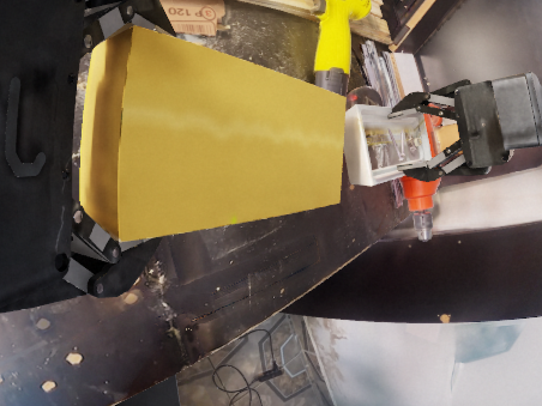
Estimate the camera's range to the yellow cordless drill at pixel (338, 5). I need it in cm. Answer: 35.3 centimeters.
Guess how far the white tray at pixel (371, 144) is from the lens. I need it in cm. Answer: 31.3 centimeters.
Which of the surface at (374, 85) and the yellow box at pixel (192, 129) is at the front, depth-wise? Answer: The yellow box at pixel (192, 129).
